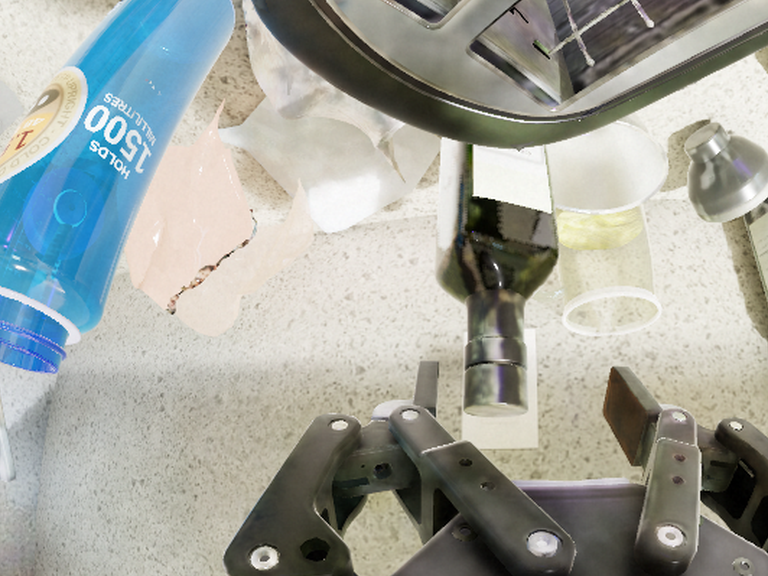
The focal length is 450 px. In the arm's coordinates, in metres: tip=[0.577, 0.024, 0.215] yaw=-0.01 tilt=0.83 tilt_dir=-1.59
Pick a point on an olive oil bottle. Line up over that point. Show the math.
Olive oil bottle: at (475, 264)
Going straight down, the gripper lands at: (496, 19)
Offset right in the picture ≈ -0.018 m
Offset up in the picture ≈ -0.014 m
Picture right, in the arm's axes = (cos(yaw), sin(yaw)) = (cos(-0.01), sin(-0.01)) = (1.000, -0.010)
Picture up, in the arm's axes = (-sin(yaw), cos(yaw)) = (0.010, 1.000)
Move = offset right × picture right + offset up × picture up = -0.018 × (1.000, -0.010) + (-0.014) × (0.010, 1.000) = (-0.018, -0.014) m
New position = tip + move = (0.577, 0.024) + (-0.018, -0.014) = (0.559, 0.010) m
Distance to move = √((-0.018)² + (-0.014)²) = 0.023 m
Lined up before the move (within 0.02 m)? 0.023 ≥ 0.02, so no
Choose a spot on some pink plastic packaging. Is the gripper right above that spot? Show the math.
Pink plastic packaging: at (175, 225)
Going straight down, the gripper lands at: (496, 19)
Offset right in the picture ≈ -0.286 m
Offset up in the picture ≈ -0.134 m
Picture right, in the arm's axes = (cos(yaw), sin(yaw)) = (cos(-0.01), sin(-0.01)) = (1.000, -0.010)
Picture up, in the arm's axes = (-sin(yaw), cos(yaw)) = (0.010, 1.000)
Move = offset right × picture right + offset up × picture up = -0.286 × (1.000, -0.010) + (-0.134) × (0.010, 1.000) = (-0.287, -0.131) m
New position = tip + move = (0.577, 0.024) + (-0.287, -0.131) = (0.290, -0.107) m
Distance to move = √((-0.287)² + (-0.131)²) = 0.315 m
Lined up (within 0.02 m)? 0.315 ≥ 0.02, so no
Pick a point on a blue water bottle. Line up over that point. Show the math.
Blue water bottle: at (81, 132)
Going straight down, the gripper lands at: (496, 19)
Offset right in the picture ≈ -0.203 m
Offset up in the picture ≈ 0.063 m, after correcting for the viewing angle (in raw pixels, the point is below the landing spot)
Picture right, in the arm's axes = (cos(yaw), sin(yaw)) = (cos(-0.01), sin(-0.01)) = (1.000, -0.010)
Picture up, in the arm's axes = (-sin(yaw), cos(yaw)) = (0.010, 1.000)
Move = offset right × picture right + offset up × picture up = -0.203 × (1.000, -0.010) + 0.063 × (0.010, 1.000) = (-0.202, 0.065) m
New position = tip + move = (0.577, 0.024) + (-0.202, 0.065) = (0.375, 0.089) m
Distance to move = √((-0.202)² + 0.065²) = 0.212 m
Lined up before the move (within 0.02 m)? 0.212 ≥ 0.02, so no
